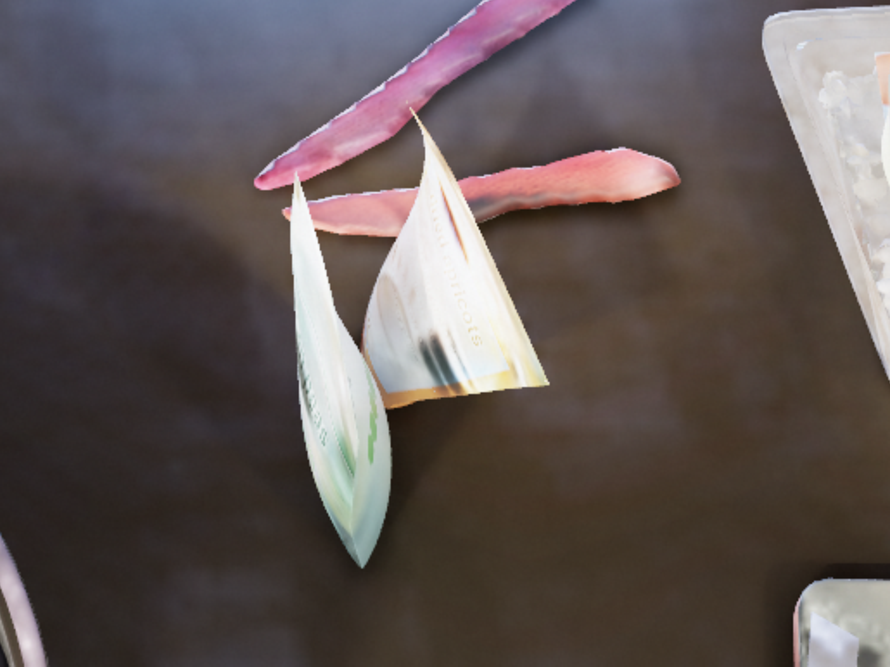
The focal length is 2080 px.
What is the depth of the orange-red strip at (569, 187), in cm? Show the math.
True size: about 2.1 cm
Endpoints: (565, 159), (572, 205)
Size in pixels = sqrt((572 - 565)^2 + (205 - 159)^2) = 47 px
Distance from the camera = focal length * true size / size in pixels = 2080 * 2.1 / 47 = 92.9 cm
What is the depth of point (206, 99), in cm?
92.8
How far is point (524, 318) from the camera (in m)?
0.888
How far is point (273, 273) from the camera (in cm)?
89.8
